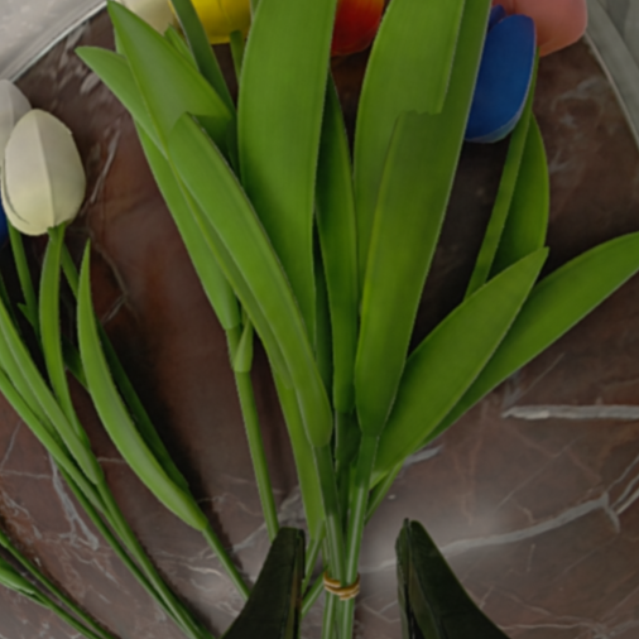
Taking depth into account, what's the distance between pixel (450,364) and pixel (513,182) (cm)? Roughly is fine.
=> 5 cm
Can you estimate how far pixel (138,537) is from pixel (364,149) (cm)? Roughly is fine.
=> 18 cm
For my depth test, please say which of pixel (326,206) and pixel (138,537) is the farther object.
=> pixel (138,537)
Need to know the nearer one: pixel (303,340) or pixel (513,182).
=> pixel (303,340)
How far does pixel (364,149) lie from the point of view of this shot (cm)? Roughly is fine.
=> 8 cm
